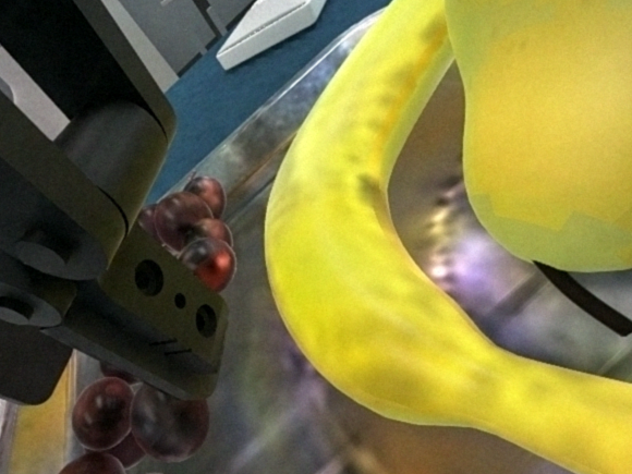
Tell me the distance between the white kitchen scale at (259, 27) and the yellow banana at (403, 355). Report lengths in centimetres. Answer: 31.2 cm
From the camera's point of view, which is nearer: the yellow banana at (403, 355) or point (256, 149)? Answer: the yellow banana at (403, 355)
Distance of the white kitchen scale at (259, 27) from the lens (centimetres)? Answer: 29.2 cm
distance from camera to point (459, 228) (centimetres)? Answer: 10.5 cm
Give me the direct distance from point (217, 237) to point (183, 319). Report lengths in centimetres. Answer: 5.3 cm
